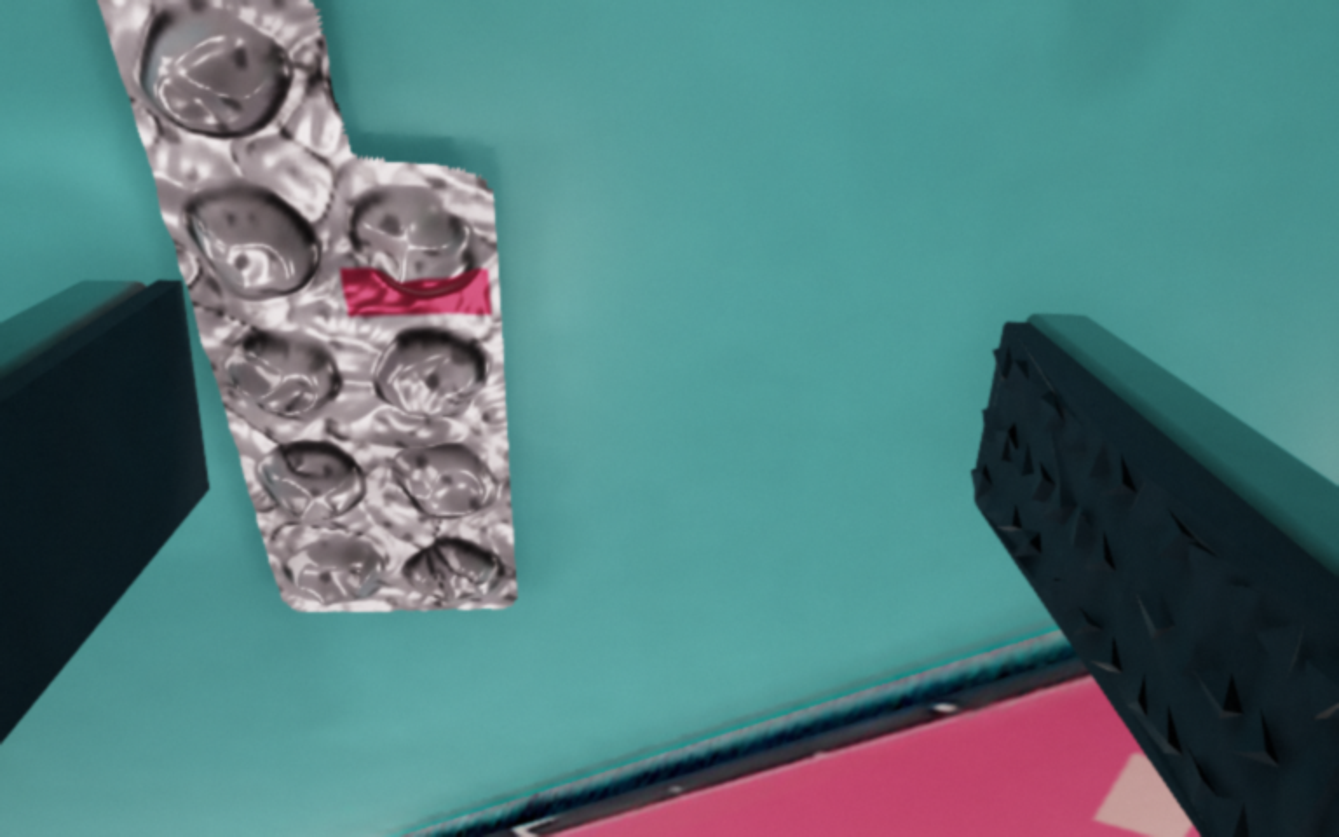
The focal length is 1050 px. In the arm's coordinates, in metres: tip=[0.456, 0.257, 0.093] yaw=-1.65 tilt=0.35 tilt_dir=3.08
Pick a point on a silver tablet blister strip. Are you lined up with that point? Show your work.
Silver tablet blister strip: at (258, 190)
Going straight down, the gripper lands at: (601, 212)
Error right in the image ≈ -0.036 m
Error up in the image ≈ 0.003 m
Image right, in the arm's axes = (cos(yaw), sin(yaw)) = (cos(-1.65), sin(-1.65)) = (-0.079, -0.997)
Image up, in the arm's axes = (-sin(yaw), cos(yaw)) = (0.997, -0.079)
Move = error right * image right + error up * image up = -0.036 * (-0.079, -0.997) + 0.003 * (0.997, -0.079) = (0.006, 0.036) m
New position = tip + move = (0.456, 0.257) + (0.006, 0.036) = (0.462, 0.293) m
Distance to move = sqrt(0.006^2 + 0.036^2) = 0.036 m
Lined up (within 0.02 m)? 0.036 >= 0.02, so no
